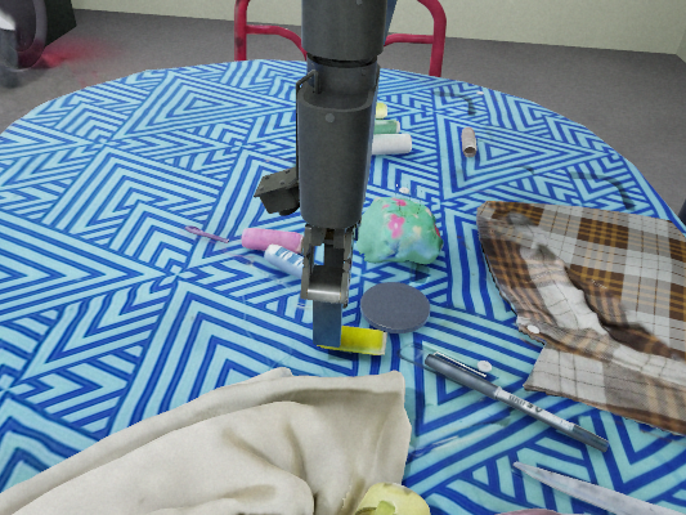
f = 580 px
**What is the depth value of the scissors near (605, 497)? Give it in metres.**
0.388m.

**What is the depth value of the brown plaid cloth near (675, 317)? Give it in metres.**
0.527m.

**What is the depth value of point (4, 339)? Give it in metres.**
0.486m.

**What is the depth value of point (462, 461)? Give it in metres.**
0.411m.

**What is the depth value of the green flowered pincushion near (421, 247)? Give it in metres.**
0.576m.

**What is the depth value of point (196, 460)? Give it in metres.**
0.324m.

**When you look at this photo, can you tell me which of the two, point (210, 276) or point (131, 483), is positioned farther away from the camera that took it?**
Point (210, 276).

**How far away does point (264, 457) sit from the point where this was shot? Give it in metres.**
0.341m.

